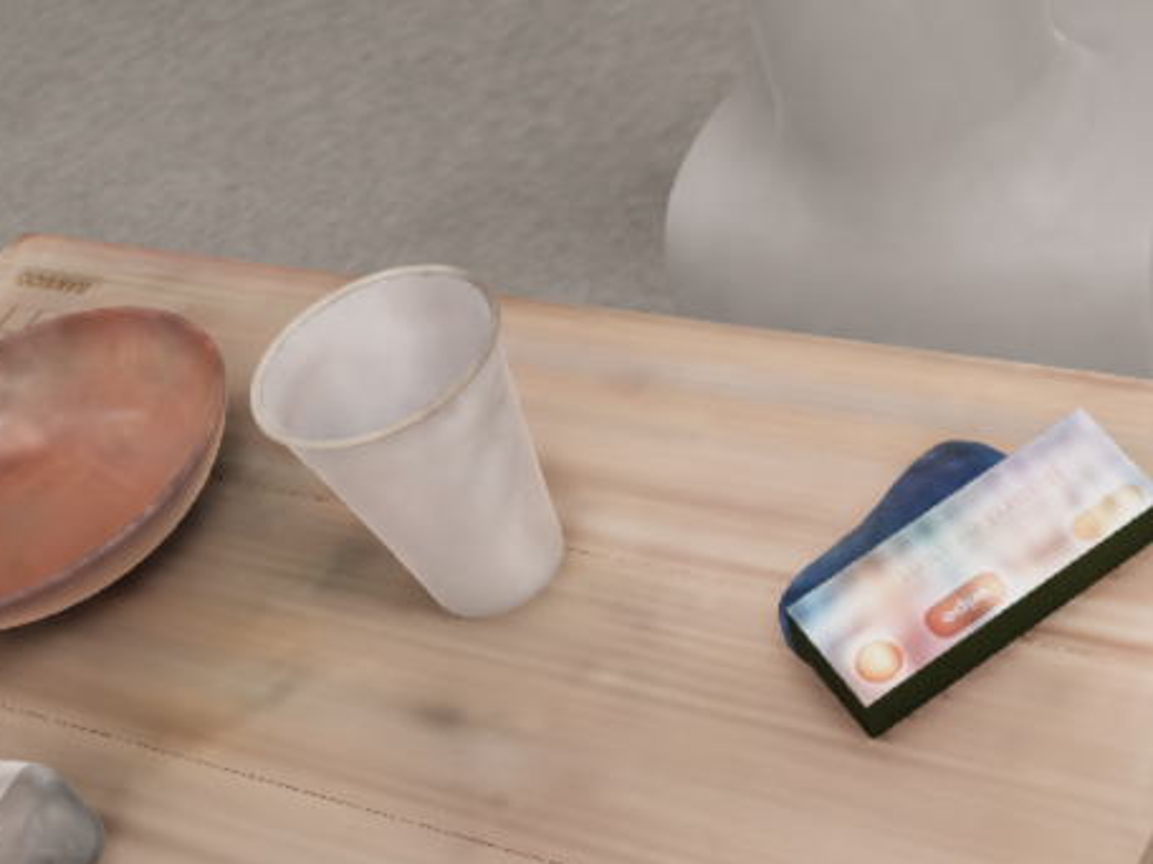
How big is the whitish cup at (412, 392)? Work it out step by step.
Real size ≈ 14.3 cm
Edges: (317, 301), (563, 539)
Apparent size = √((563 - 317)² + (539 - 301)²) = 342 px
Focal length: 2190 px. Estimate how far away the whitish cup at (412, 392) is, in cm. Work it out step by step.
Depth = focal length × real size / apparent size = 2190 × 14.3 / 342 = 91.6 cm
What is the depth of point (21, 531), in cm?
106.1
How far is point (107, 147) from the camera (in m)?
2.24
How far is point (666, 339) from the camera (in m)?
1.04
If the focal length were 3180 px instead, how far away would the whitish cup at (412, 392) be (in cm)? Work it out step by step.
Depth = focal length × real size / apparent size = 3180 × 14.3 / 342 = 133.0 cm
